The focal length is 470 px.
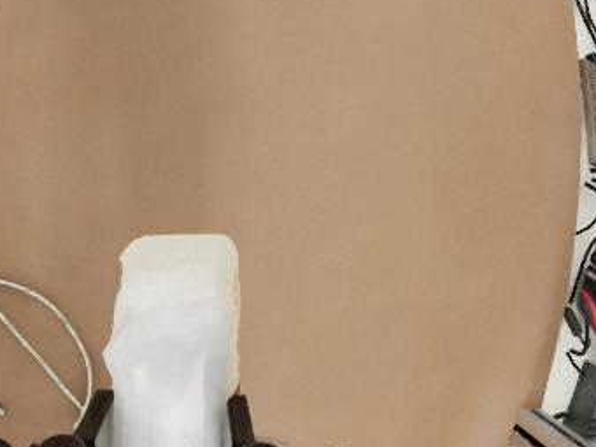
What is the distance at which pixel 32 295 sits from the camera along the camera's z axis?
0.359 metres

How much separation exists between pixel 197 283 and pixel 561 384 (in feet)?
1.743

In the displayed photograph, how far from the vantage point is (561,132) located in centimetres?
45.8

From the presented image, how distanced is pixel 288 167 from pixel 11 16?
28.9 centimetres

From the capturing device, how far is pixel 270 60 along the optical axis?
0.391m

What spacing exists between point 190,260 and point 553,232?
0.442 m

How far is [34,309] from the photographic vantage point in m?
0.360

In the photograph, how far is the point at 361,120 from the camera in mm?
410

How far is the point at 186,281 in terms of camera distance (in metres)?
0.141

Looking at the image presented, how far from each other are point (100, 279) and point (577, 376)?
0.556 metres

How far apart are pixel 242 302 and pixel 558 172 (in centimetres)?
36.1

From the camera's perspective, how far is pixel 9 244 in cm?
35.3

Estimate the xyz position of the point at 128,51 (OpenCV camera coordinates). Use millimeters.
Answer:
(-139, -151, 365)

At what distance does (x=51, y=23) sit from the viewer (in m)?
0.349

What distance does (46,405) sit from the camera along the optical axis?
14.44 inches

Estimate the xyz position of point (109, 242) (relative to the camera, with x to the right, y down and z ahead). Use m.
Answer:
(-0.158, 0.016, 0.372)

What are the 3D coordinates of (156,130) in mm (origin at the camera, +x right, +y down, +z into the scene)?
(-116, -79, 374)

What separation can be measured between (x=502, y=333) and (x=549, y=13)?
0.352 meters
